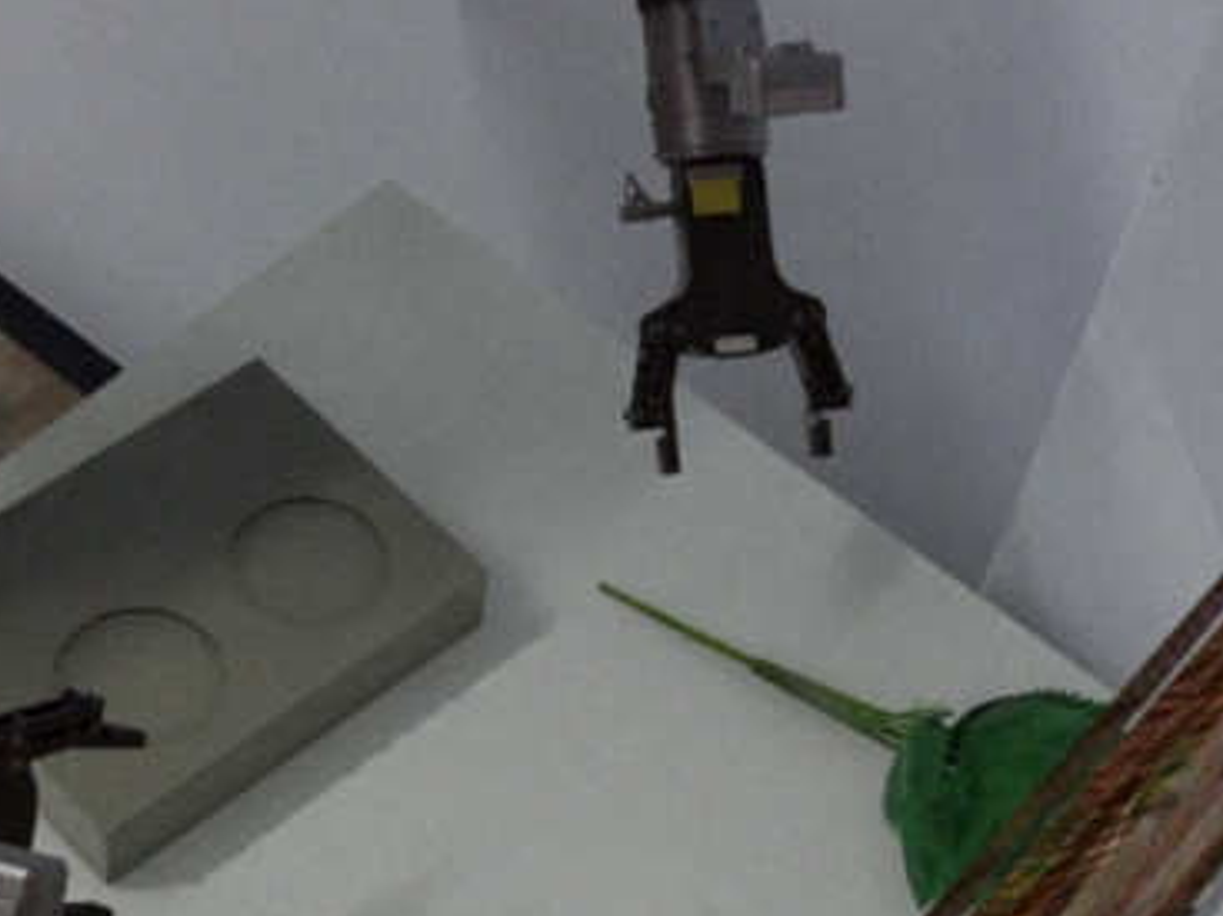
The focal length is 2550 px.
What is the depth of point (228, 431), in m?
1.318
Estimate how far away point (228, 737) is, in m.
1.210
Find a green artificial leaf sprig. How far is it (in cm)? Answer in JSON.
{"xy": [991, 744], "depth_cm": 123.2}
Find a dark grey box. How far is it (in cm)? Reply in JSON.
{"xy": [204, 644], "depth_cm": 124.2}
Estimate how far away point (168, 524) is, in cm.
127.8
